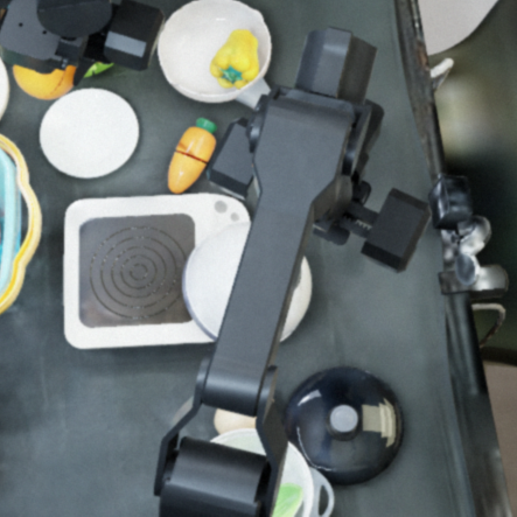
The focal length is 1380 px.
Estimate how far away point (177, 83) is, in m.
1.45
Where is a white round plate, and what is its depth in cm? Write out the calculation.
Position in the image: (90, 142)
Endpoints: (39, 133), (138, 133)
Apparent size = 138 - 39 = 99 px
Real size ~ 10.1 cm
Distance from the camera = focal length * real size / apparent size = 1380 * 10.1 / 99 = 140.8 cm
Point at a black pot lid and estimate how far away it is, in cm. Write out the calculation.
Position in the image: (326, 432)
Endpoints: (304, 381), (388, 465)
Apparent size = sqrt((388 - 304)**2 + (465 - 381)**2) = 119 px
Real size ~ 11.4 cm
Distance from the camera = focal length * real size / apparent size = 1380 * 11.4 / 119 = 132.2 cm
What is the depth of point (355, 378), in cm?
133.5
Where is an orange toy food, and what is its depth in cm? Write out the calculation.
Position in the image: (177, 183)
Endpoints: (176, 193), (190, 157)
Apparent size = sqrt((190 - 176)**2 + (193 - 157)**2) = 39 px
Real size ~ 3.9 cm
Distance from the camera = focal length * real size / apparent size = 1380 * 3.9 / 39 = 138.0 cm
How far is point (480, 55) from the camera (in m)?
1.73
